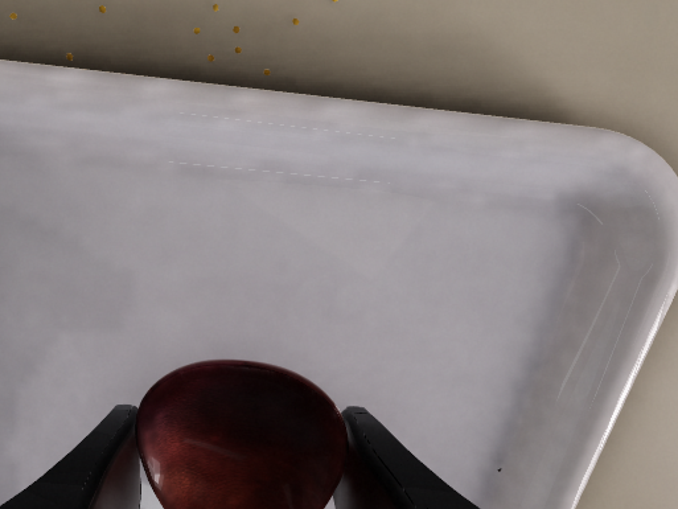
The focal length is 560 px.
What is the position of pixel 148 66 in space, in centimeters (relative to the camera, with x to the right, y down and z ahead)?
(-4.4, -4.2, 12.3)

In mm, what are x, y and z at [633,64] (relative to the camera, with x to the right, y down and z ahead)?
(64, -42, 143)

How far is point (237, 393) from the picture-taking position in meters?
0.10

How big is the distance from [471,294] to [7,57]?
0.412 feet

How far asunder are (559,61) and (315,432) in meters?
0.10

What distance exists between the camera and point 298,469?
0.12 m

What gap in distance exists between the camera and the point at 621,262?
0.499 feet

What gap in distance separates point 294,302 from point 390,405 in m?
0.04

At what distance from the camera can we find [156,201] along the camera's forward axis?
0.13 meters

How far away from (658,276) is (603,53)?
0.176ft

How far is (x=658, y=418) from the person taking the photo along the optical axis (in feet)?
0.60

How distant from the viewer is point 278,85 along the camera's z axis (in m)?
0.13

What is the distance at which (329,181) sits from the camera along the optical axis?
0.445ft

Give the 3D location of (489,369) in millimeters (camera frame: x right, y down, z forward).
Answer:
(39, 33, 163)

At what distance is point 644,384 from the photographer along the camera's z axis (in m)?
0.18

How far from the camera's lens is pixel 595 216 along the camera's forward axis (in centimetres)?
15.0
